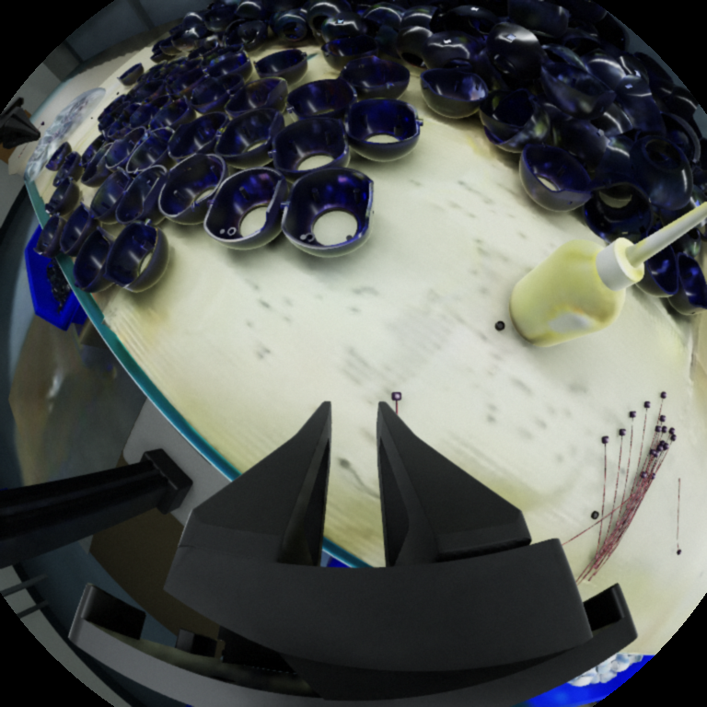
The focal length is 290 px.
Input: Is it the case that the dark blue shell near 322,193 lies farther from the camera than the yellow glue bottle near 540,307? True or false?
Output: true
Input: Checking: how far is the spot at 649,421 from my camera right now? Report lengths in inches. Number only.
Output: 6.2
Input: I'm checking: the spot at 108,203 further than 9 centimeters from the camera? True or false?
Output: true
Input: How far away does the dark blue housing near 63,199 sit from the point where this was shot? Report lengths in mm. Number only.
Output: 221
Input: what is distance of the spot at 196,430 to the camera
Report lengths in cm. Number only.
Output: 19.0
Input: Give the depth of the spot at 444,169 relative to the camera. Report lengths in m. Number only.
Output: 0.200
